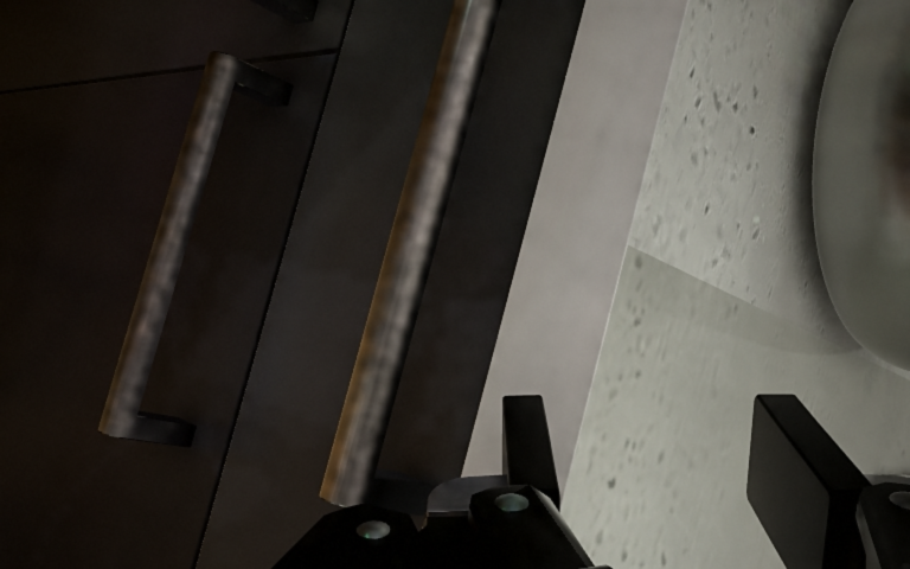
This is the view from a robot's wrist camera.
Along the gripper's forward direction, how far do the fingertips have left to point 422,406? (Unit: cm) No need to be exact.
13 cm
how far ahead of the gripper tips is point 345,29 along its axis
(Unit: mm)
265 mm
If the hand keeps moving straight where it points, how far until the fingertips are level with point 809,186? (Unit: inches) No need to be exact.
6 in
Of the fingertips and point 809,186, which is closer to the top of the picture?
point 809,186
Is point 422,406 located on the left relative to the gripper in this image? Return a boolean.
true
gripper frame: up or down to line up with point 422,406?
down
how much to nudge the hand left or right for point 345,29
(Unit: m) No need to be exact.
0.09 m left
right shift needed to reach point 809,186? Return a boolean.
true
